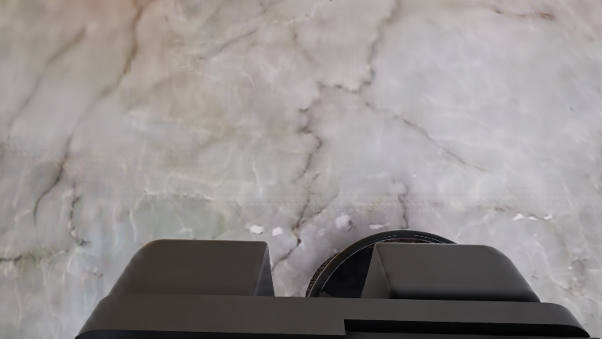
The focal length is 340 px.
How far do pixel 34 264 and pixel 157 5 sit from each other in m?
0.236

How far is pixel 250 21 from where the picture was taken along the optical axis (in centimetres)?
29.8

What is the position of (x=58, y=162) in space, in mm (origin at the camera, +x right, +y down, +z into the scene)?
(-194, -5, 269)

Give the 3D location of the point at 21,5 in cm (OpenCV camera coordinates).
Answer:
(-25.8, -15.2, 31.0)

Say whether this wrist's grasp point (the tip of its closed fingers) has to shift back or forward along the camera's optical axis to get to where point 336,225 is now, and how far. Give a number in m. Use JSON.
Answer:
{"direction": "forward", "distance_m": 0.094}

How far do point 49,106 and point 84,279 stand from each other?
148 millimetres

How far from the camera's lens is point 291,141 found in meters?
0.268

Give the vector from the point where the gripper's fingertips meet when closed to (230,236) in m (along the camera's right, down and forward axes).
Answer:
(-0.057, -0.010, 0.094)

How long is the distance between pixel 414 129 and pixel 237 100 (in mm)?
145

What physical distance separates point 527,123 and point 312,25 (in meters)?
0.195

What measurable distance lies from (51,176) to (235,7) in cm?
20.9

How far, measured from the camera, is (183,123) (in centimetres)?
27.5

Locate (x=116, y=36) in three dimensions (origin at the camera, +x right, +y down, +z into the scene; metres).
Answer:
(-0.164, -0.118, 0.298)

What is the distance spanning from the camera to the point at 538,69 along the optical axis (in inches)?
10.96

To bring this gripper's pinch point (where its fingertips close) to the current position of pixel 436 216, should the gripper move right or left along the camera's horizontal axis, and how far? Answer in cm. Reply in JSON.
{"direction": "right", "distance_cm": 9.7}

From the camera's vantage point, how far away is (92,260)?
24.9 cm

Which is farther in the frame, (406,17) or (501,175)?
(406,17)

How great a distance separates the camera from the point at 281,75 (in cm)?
28.4

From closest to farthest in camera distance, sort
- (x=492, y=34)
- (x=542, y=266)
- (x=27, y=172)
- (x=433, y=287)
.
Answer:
(x=433, y=287), (x=542, y=266), (x=27, y=172), (x=492, y=34)

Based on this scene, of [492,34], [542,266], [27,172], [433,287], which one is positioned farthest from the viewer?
[492,34]

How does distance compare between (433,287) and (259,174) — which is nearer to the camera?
(433,287)

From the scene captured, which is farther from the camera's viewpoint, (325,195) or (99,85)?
(99,85)

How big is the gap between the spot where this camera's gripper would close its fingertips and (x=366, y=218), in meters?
0.108

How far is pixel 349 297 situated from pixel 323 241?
0.141 feet

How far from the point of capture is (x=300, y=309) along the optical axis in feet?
0.129

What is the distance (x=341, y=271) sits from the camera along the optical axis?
22.8 cm

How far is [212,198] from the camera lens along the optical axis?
258 mm
